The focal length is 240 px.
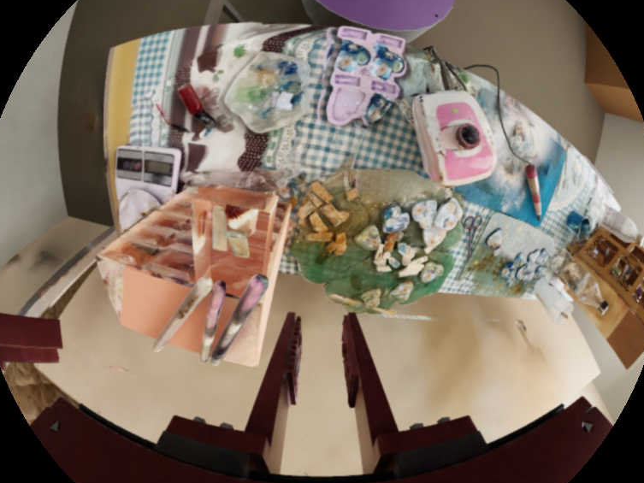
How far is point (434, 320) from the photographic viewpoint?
697mm

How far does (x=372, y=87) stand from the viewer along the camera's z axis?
0.953 feet

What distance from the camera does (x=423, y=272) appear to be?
44.2cm

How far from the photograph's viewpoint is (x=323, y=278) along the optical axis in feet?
1.481

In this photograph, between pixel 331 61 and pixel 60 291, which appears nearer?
pixel 331 61

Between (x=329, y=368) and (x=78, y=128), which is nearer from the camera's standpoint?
(x=329, y=368)

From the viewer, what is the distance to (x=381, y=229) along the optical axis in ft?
1.319

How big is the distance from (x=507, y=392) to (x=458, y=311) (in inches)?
14.18

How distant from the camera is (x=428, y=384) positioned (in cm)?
50.6

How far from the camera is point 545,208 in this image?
37.9 cm

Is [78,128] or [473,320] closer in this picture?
[473,320]

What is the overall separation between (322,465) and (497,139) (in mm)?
696

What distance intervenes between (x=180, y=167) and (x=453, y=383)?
2.707ft

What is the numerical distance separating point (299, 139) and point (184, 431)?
1.167 feet

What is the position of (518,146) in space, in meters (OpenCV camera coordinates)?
(0.369, -0.179, 0.313)

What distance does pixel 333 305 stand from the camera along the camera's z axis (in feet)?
2.189

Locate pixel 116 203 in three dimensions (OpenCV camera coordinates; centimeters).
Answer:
(-43.6, -8.1, 36.8)

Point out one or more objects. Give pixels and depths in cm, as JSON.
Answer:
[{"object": "white digital scale", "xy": [140, 171], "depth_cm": 32.2}, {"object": "purple silicone mould", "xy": [364, 84], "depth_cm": 28.5}, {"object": "green scalloped slab", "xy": [353, 267], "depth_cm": 44.0}, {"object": "clear shallow container", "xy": [247, 91], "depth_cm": 28.9}]
